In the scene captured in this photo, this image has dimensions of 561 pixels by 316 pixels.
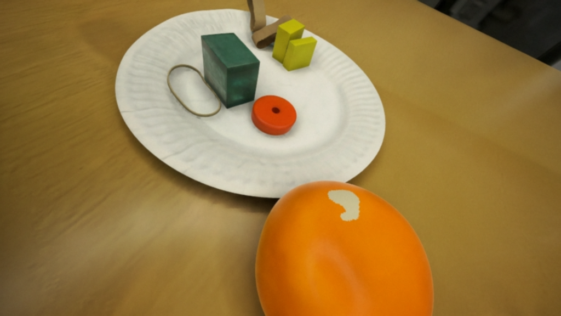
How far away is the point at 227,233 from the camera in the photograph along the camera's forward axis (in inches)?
4.54

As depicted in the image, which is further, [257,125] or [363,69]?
[363,69]

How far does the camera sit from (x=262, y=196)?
0.113 metres

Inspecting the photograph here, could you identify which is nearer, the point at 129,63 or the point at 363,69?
the point at 129,63

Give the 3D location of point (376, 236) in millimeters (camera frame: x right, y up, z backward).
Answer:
(37, -30, -75)

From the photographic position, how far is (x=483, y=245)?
0.153m

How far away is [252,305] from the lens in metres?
0.100

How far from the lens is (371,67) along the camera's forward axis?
0.867 feet

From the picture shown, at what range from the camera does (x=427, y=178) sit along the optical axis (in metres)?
0.178

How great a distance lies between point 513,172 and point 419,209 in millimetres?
155

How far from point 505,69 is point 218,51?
564mm

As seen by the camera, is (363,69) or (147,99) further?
(363,69)

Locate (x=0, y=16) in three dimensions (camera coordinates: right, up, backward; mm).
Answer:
(-232, 117, -162)

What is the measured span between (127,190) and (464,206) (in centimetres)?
25.8

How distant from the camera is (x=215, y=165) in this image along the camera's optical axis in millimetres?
119

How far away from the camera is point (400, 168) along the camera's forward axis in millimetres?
176

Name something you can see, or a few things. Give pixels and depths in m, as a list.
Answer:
- rubber band (171, 88): 0.153 m
- yellow block (296, 49): 0.191 m
- small orange toy (263, 111): 0.154 m
- dark green block (225, 50): 0.140 m

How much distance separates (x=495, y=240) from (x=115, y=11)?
41.0 centimetres
